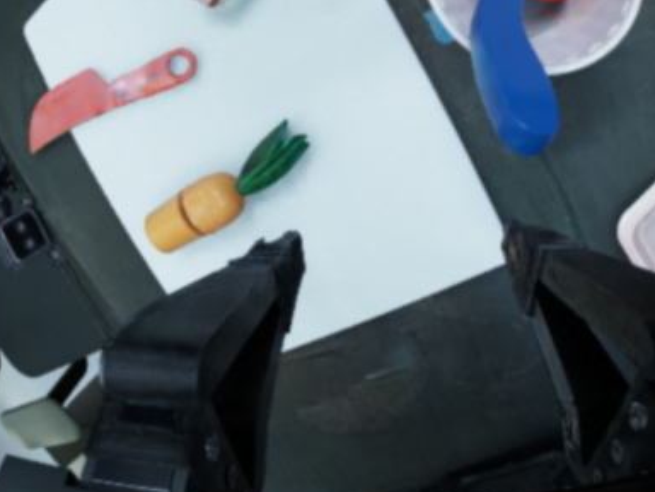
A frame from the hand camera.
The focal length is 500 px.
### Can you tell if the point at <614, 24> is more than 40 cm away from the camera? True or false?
false

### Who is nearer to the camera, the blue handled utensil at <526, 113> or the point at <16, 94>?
Pretty sure it's the blue handled utensil at <526, 113>.

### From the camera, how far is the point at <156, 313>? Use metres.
0.093 m, roughly.

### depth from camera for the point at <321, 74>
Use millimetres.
Roughly 313 mm.

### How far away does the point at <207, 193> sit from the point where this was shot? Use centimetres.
32.6 cm.

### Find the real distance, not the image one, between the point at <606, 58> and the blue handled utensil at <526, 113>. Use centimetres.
Approximately 17.1 cm.

